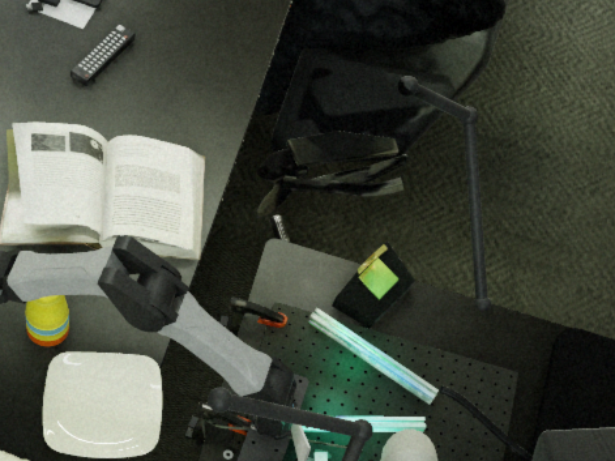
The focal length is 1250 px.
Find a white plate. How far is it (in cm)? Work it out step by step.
Pixel: (78, 421)
Opposite edges: (43, 405), (161, 405)
Span in pixels = 161 - 43 = 118 px
True span ≈ 21.0 cm
Distance = focal length × true span / span in pixels = 1250 × 21.0 / 118 = 222.5 cm
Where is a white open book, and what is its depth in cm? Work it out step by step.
Pixel: (152, 192)
Opposite edges: (9, 182), (203, 197)
Span in pixels = √((203 - 9)² + (197 - 182)²) = 195 px
True span ≈ 38.1 cm
Distance = focal length × true span / span in pixels = 1250 × 38.1 / 195 = 244.2 cm
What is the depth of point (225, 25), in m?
2.730
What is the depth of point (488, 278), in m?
3.365
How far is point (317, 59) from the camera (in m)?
3.070
